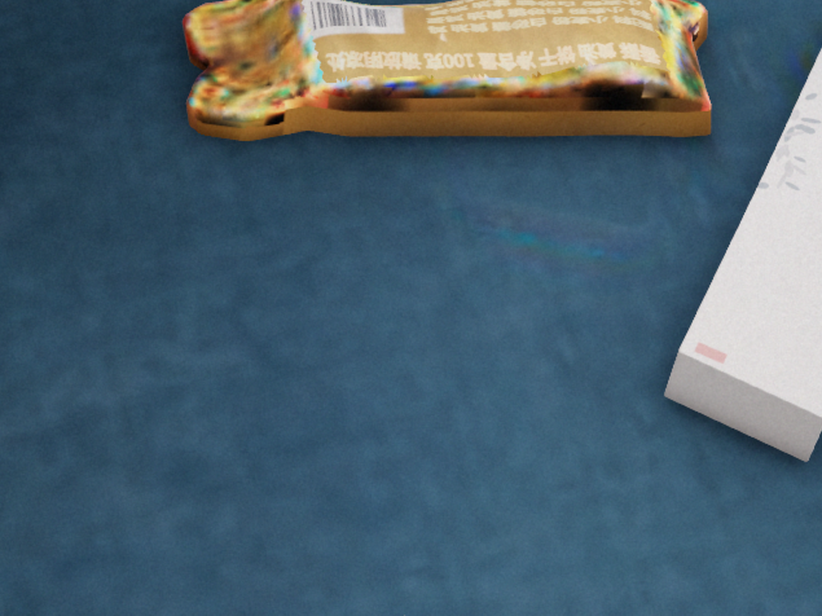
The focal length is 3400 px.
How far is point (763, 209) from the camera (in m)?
1.273
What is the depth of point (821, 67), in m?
1.308
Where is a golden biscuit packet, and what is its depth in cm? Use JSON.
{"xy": [550, 45], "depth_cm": 130.5}
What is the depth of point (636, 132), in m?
1.326
